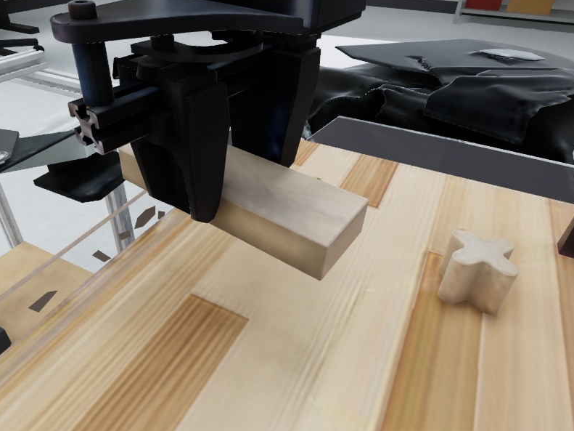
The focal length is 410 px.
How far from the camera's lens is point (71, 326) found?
0.17m

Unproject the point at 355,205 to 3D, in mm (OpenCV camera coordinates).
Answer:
(21, -3, 130)

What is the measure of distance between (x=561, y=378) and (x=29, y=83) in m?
0.56

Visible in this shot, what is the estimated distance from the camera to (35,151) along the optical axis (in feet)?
0.79

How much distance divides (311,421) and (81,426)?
0.259ft

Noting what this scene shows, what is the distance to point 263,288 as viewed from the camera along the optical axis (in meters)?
0.19

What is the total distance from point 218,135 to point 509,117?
1.085ft

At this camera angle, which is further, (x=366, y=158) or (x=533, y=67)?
(x=533, y=67)

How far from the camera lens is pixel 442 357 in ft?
0.56

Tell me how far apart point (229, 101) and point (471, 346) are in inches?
5.44

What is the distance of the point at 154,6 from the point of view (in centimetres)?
8.8

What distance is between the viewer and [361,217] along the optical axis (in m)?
0.13

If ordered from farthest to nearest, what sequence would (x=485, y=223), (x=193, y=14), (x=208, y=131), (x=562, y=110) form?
(x=562, y=110) > (x=485, y=223) > (x=208, y=131) > (x=193, y=14)

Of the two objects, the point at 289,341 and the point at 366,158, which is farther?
the point at 366,158

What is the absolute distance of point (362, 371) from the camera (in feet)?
0.53

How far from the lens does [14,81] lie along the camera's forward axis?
473 millimetres

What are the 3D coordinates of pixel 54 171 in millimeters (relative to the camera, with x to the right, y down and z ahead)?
(-178, -34, 298)
